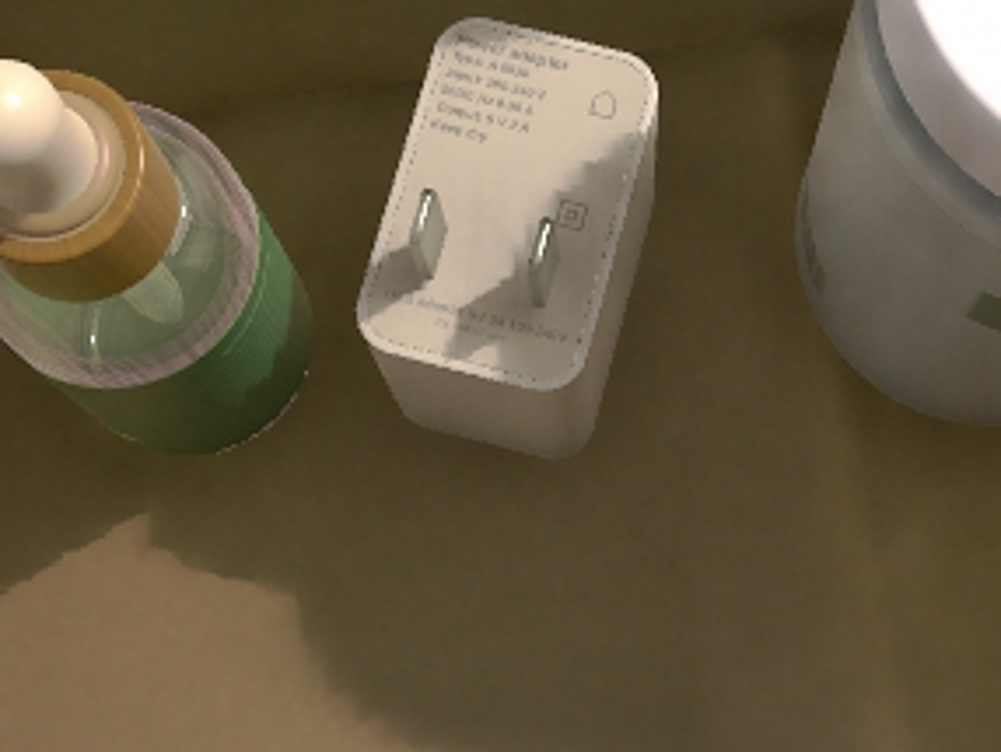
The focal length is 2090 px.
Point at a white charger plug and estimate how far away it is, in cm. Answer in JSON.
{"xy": [449, 327], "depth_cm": 22.8}
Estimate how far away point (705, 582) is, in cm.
26.4
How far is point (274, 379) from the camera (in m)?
0.253
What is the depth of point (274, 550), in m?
0.265
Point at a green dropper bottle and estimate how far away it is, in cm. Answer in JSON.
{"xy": [239, 344], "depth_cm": 23.3}
